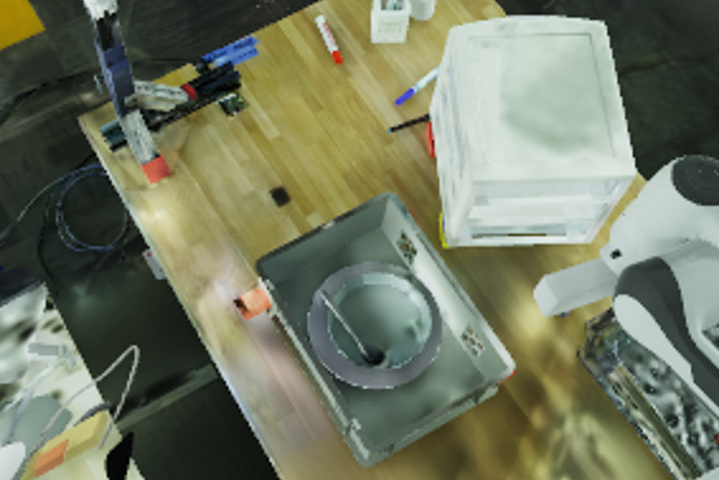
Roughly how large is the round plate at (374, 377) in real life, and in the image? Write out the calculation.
True span ≈ 24.3 cm
Edge pixels: (308, 325), (441, 325)
Apparent span = 441 - 308 = 133 px
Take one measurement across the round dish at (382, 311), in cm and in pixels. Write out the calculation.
True span ≈ 18.8 cm
Edge pixels: (328, 322), (431, 322)
Apparent span = 431 - 328 = 103 px
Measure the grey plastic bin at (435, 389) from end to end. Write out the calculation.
True span ≈ 41.2 cm
Edge pixels: (322, 225), (443, 424)
Apparent span = √((443 - 322)² + (424 - 225)²) = 233 px
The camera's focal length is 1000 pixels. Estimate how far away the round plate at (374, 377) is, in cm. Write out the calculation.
Distance from the camera = focal length · true span / apparent span = 1000 · 24.3 / 133 = 182.7 cm
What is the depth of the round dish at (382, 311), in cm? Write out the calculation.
Distance from the camera = focal length · true span / apparent span = 1000 · 18.8 / 103 = 182.5 cm
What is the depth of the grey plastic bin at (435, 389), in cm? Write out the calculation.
Distance from the camera = focal length · true span / apparent span = 1000 · 41.2 / 233 = 176.8 cm
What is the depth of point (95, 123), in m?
2.02
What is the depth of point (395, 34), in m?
2.07
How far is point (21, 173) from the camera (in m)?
2.84
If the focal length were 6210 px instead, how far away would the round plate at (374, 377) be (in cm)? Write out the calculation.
Distance from the camera = focal length · true span / apparent span = 6210 · 24.3 / 133 = 1134.6 cm
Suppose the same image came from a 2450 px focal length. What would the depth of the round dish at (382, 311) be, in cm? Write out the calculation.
Distance from the camera = focal length · true span / apparent span = 2450 · 18.8 / 103 = 447.2 cm
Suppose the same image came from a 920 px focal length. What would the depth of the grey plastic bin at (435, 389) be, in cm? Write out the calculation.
Distance from the camera = focal length · true span / apparent span = 920 · 41.2 / 233 = 162.7 cm
